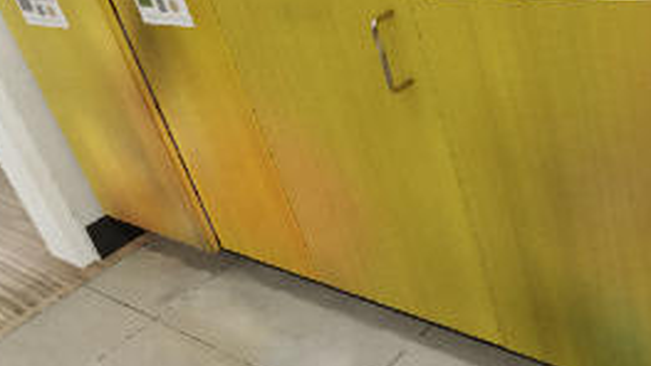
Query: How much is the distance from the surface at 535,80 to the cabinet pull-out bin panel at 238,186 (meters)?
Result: 0.82 m
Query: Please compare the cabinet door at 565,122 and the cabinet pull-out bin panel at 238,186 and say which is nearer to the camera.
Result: the cabinet door
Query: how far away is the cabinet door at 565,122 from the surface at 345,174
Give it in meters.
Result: 0.48 m
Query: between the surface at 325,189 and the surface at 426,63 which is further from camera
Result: the surface at 325,189
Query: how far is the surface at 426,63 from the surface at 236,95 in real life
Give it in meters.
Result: 0.48 m
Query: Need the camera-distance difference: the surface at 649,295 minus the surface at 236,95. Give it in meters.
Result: -0.48 m
